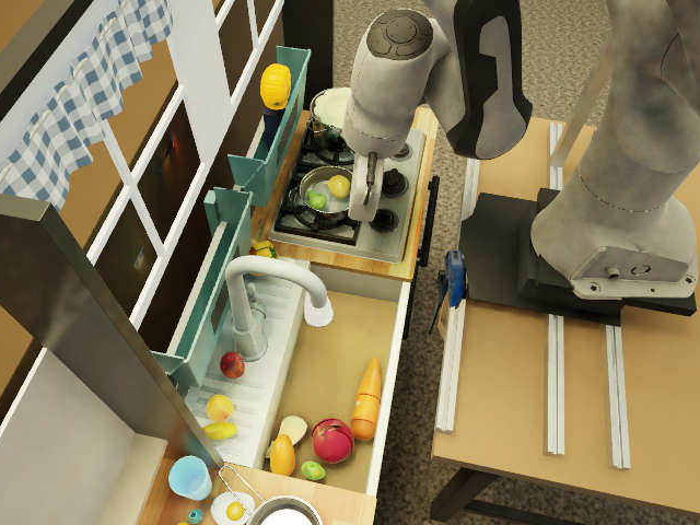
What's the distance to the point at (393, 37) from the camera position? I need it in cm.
59 centimetres.

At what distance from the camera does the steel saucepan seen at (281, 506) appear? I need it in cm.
Maybe 68 centimetres.

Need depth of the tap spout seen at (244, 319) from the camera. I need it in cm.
That's 71 centimetres.

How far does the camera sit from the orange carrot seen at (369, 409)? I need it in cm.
I'd say 80 centimetres.

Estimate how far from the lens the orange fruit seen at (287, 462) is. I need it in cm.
That's 76 centimetres.

